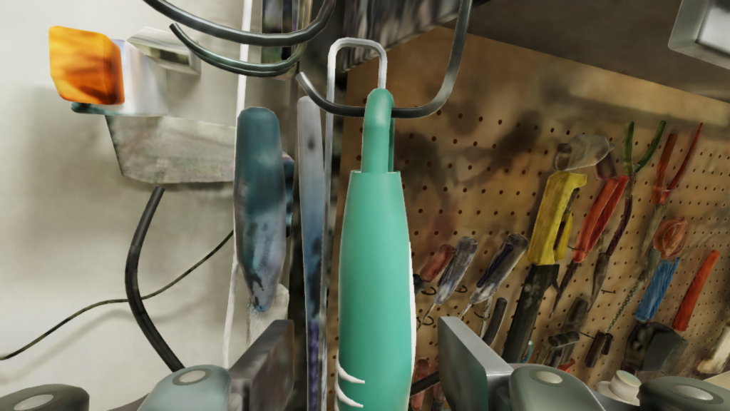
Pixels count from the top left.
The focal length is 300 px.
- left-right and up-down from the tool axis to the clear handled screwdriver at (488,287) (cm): 12 right, 2 down
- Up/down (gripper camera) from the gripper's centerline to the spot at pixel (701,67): up
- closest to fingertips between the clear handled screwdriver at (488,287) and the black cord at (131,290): black cord
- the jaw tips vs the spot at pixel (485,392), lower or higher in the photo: higher
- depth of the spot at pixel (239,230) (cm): 13
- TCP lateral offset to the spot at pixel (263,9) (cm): 7 left
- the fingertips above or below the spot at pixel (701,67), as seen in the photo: below
